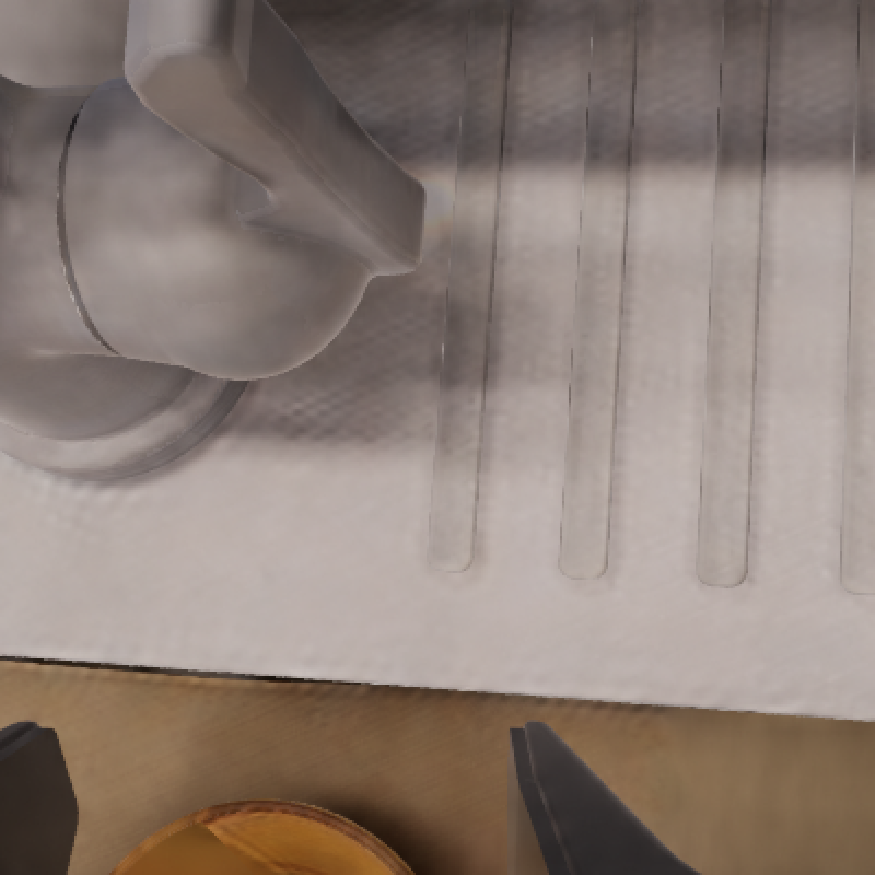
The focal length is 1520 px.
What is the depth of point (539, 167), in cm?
21.3
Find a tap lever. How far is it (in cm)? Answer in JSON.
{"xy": [215, 160], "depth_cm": 15.7}
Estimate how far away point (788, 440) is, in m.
0.199
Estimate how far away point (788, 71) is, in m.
0.207
